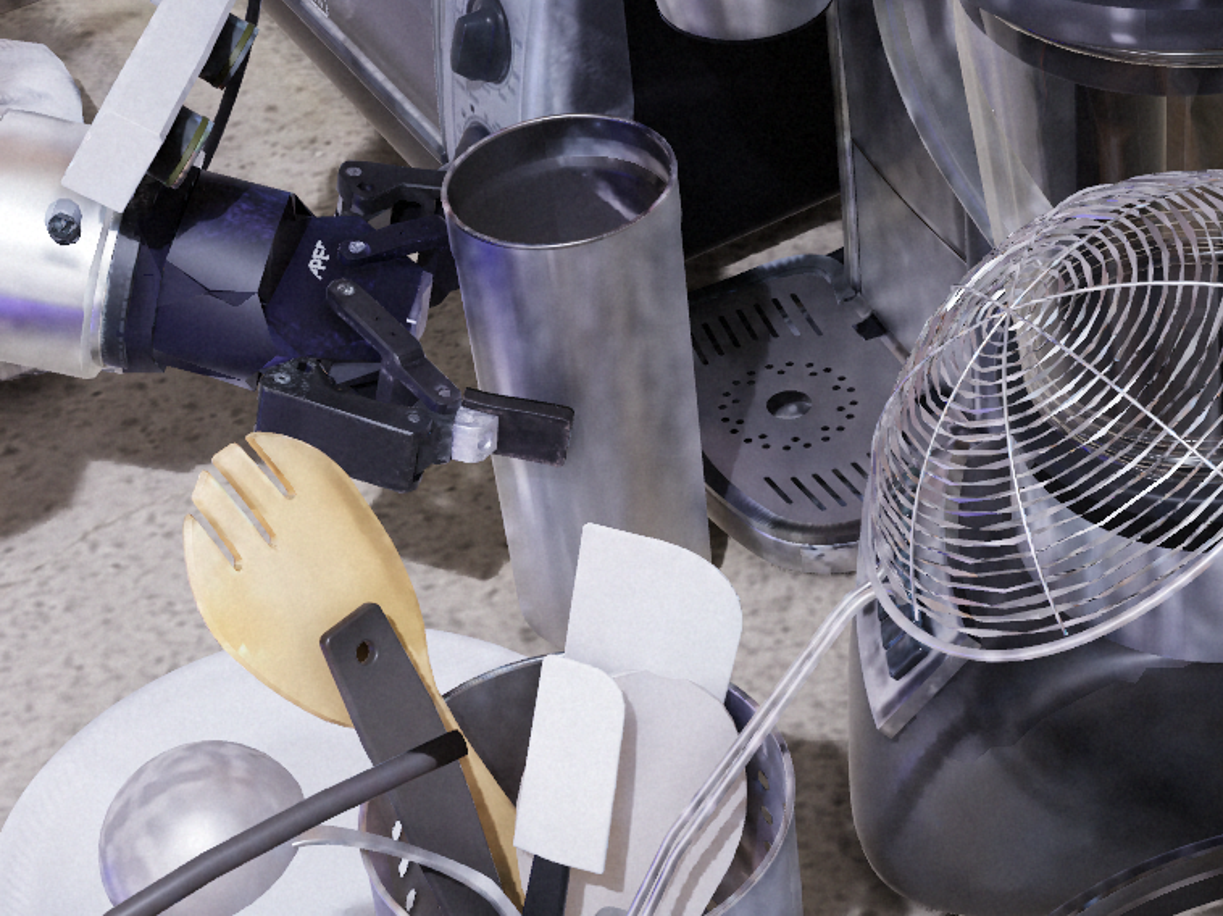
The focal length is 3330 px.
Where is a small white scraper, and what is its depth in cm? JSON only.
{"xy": [581, 831], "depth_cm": 93.9}
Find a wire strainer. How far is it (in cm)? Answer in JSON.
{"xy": [1018, 241], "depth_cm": 89.1}
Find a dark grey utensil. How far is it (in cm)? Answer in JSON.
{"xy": [381, 729], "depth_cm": 90.3}
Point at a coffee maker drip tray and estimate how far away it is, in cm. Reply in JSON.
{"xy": [736, 457], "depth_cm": 127.2}
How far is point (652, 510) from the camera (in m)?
1.178
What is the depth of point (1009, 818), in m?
1.075
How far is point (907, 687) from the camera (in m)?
1.081
